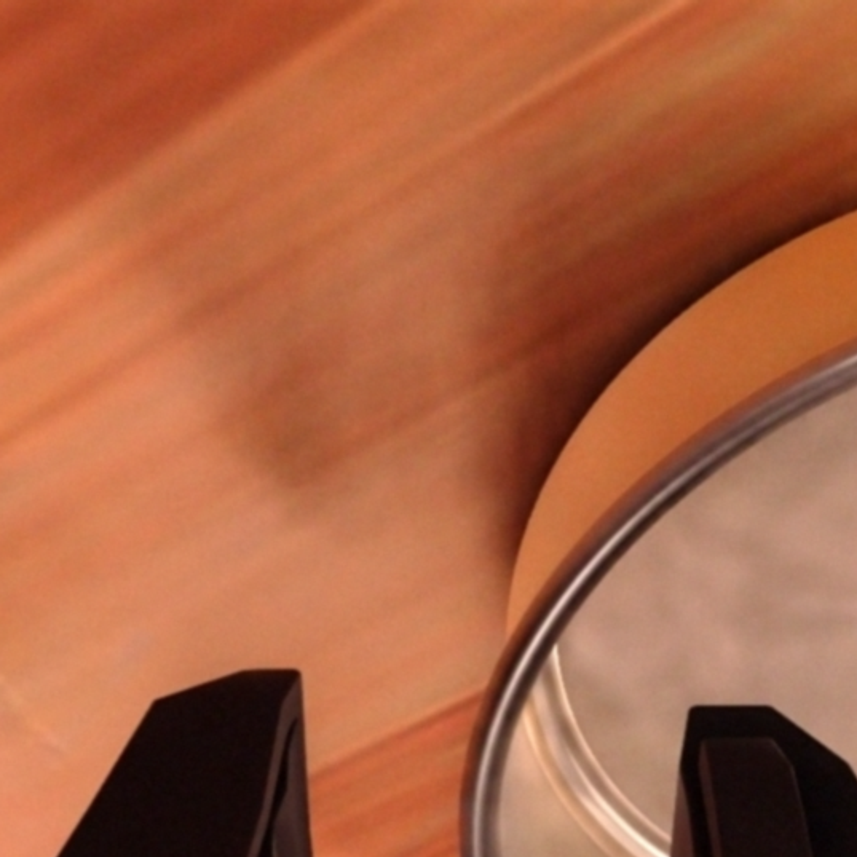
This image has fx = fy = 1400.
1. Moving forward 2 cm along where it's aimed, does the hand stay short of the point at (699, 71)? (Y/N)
Y
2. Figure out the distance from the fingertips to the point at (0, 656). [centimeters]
roughly 5.7 cm
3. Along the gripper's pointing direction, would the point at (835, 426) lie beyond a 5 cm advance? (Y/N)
N
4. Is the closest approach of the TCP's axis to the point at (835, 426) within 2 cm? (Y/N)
N
